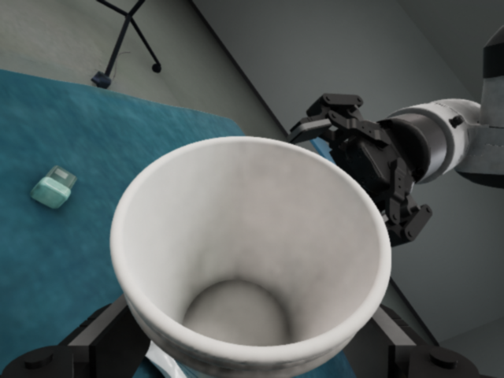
Which way is the small translucent box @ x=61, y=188 from the hand, and how far along each of the hand's axes? Answer in centimetres.
Answer:
Left: 16.8 cm, up: 3.6 cm, forward: 16.1 cm
